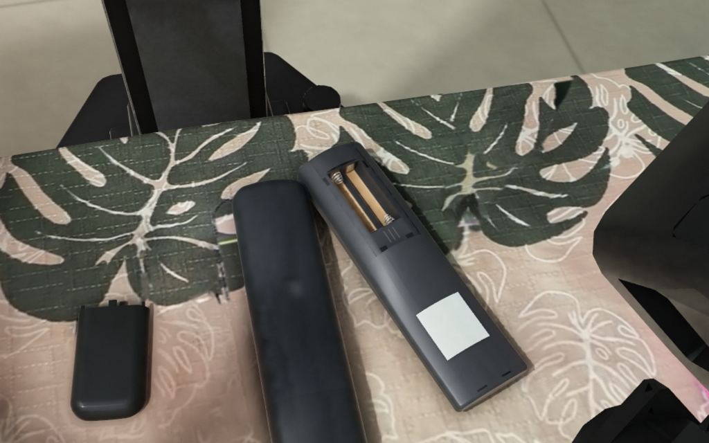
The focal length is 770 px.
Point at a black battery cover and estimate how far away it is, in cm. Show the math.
Location: (110, 345)
Edges: (107, 420), (112, 299)
Span in pixels = √((112 − 107)² + (420 − 299)²) = 121 px
Real span ≈ 6.6 cm
Depth = focal length × real span ÷ span in pixels = 770 × 6.6 ÷ 121 = 42.0 cm
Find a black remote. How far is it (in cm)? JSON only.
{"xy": [458, 352], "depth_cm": 41.0}
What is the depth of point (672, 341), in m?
0.177
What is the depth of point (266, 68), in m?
1.169
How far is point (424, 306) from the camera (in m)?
0.422
